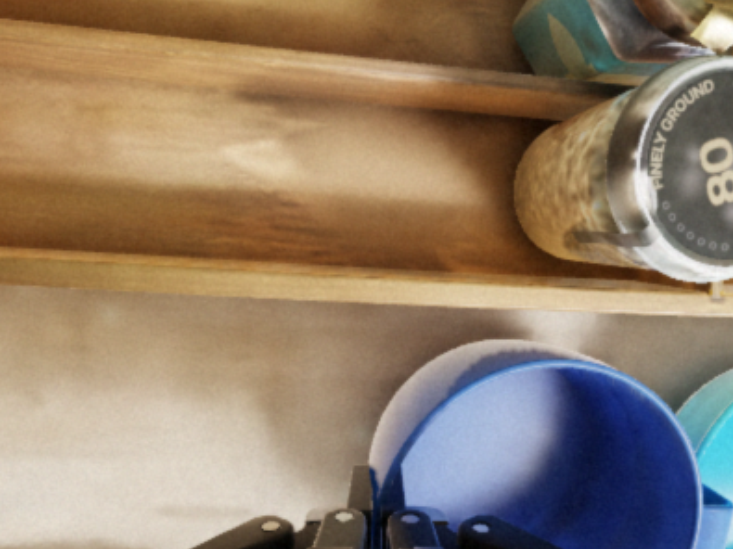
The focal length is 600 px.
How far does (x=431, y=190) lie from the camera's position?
0.217 meters

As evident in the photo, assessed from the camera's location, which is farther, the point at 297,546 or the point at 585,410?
the point at 585,410

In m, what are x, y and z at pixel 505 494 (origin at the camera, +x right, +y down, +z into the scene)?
(0.055, 0.086, 0.232)

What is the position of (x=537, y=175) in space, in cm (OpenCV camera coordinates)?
(5.6, -3.3, 19.4)

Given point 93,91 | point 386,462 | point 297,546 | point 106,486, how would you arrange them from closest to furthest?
point 297,546 → point 386,462 → point 93,91 → point 106,486

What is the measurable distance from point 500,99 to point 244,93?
8.7 cm

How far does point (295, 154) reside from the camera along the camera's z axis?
211 mm

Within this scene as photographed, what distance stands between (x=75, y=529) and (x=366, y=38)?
20.7 centimetres

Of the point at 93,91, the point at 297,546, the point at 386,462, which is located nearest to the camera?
the point at 297,546

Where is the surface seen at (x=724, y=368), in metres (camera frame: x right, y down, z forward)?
(0.152, 0.040, 0.249)

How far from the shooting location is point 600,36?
166 mm

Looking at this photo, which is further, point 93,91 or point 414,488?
point 414,488

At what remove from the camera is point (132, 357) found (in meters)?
0.219

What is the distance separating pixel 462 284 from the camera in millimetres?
177

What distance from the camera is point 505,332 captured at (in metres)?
0.236

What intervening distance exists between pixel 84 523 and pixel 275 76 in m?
0.174

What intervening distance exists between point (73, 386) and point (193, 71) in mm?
120

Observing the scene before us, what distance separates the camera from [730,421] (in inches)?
9.68

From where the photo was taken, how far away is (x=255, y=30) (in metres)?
0.206

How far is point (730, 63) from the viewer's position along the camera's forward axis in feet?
0.452

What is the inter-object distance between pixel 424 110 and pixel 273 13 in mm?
62

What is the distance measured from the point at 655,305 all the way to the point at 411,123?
10.3cm

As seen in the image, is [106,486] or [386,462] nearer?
[386,462]
